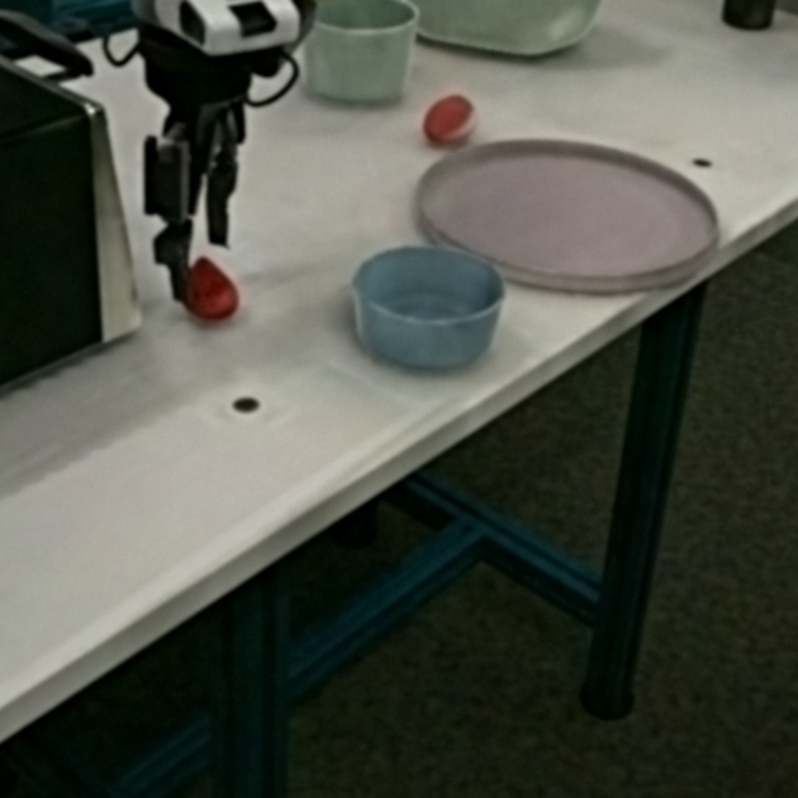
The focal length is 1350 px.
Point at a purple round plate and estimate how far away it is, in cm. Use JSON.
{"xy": [596, 206], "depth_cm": 122.2}
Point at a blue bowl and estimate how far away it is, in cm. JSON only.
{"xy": [418, 310], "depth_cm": 104.6}
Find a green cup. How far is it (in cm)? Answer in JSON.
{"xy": [349, 31], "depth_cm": 134.6}
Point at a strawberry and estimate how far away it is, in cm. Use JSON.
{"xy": [211, 280], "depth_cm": 100.2}
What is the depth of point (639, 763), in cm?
160.0
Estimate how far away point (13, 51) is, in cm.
144.8
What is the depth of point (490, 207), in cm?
120.7
